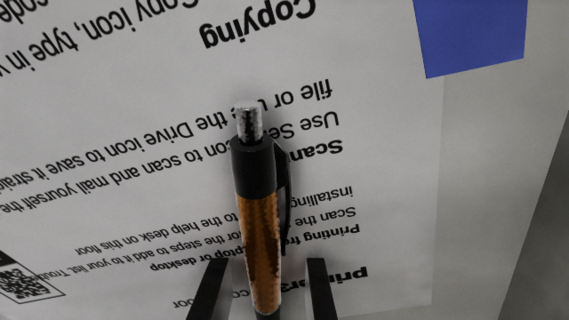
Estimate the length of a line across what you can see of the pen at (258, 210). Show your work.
Physical span ~ 1.7 cm
Edges: (238, 212), (291, 207)
Span in pixels = sqrt((291 - 238)**2 + (212 - 207)**2) = 53 px
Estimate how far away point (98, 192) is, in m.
0.077
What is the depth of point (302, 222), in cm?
8.4
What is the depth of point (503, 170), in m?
0.072
